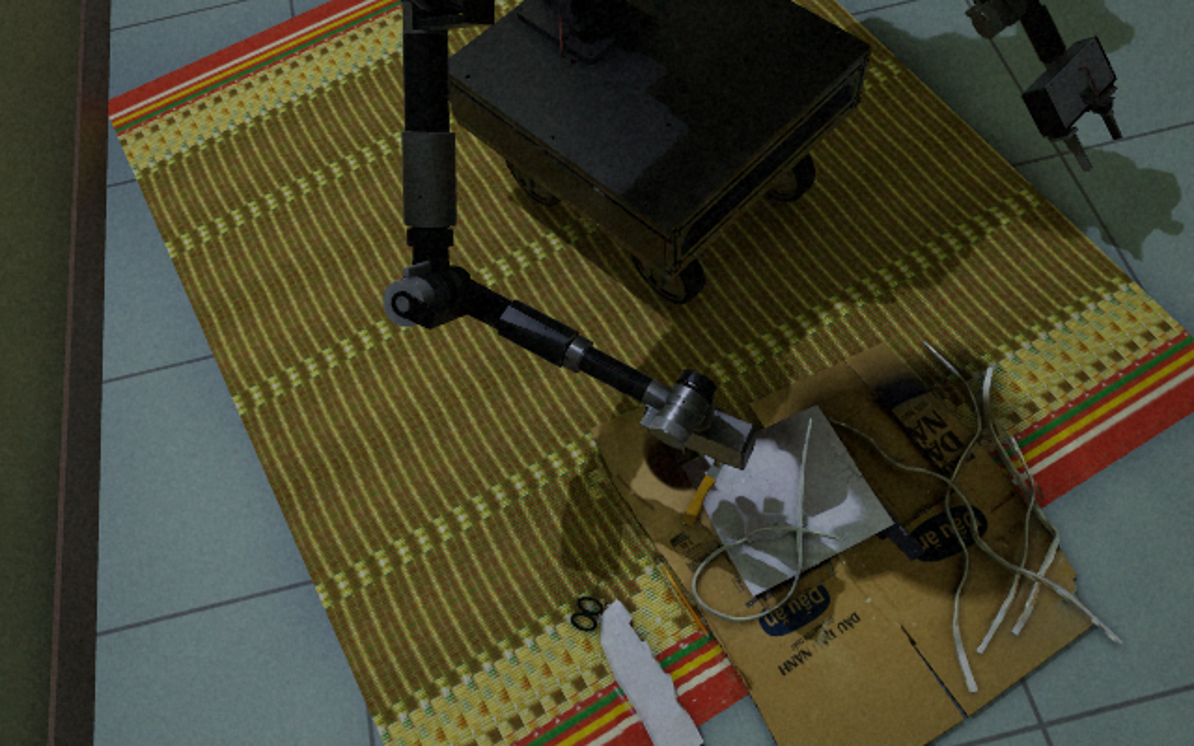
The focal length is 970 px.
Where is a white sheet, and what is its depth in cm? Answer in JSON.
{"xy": [771, 502], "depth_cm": 164.7}
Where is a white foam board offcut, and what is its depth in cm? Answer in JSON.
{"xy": [663, 702], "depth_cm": 151.1}
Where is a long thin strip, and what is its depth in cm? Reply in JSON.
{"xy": [946, 502], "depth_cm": 161.2}
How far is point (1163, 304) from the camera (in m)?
1.77
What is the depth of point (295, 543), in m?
1.69
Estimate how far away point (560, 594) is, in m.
1.61
